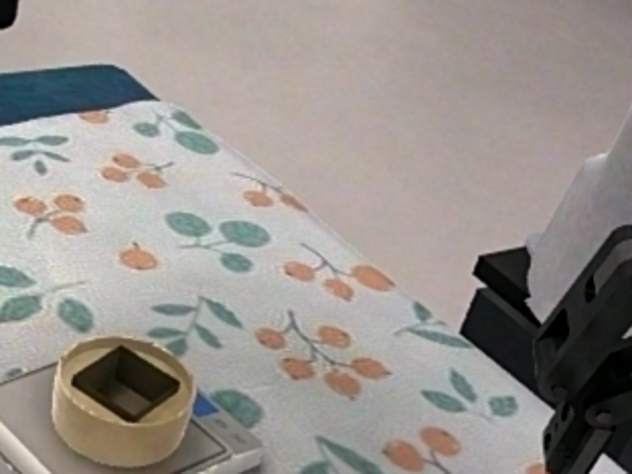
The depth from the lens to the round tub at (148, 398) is 57.7 cm.
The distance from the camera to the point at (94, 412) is 53.5 cm.
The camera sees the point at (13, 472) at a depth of 52.4 cm.
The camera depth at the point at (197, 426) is 58.2 cm.
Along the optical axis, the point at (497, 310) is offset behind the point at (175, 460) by 24.4 cm.
